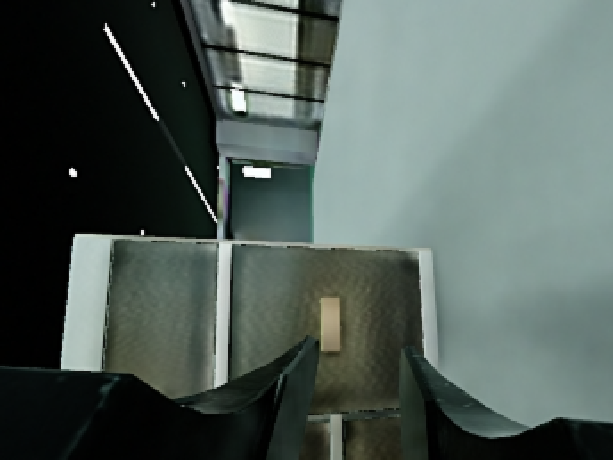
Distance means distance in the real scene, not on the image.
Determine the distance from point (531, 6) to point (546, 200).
around 0.089 metres
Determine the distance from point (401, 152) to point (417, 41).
around 0.084 metres
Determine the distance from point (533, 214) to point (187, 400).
around 0.149 metres
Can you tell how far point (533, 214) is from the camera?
around 0.141 metres
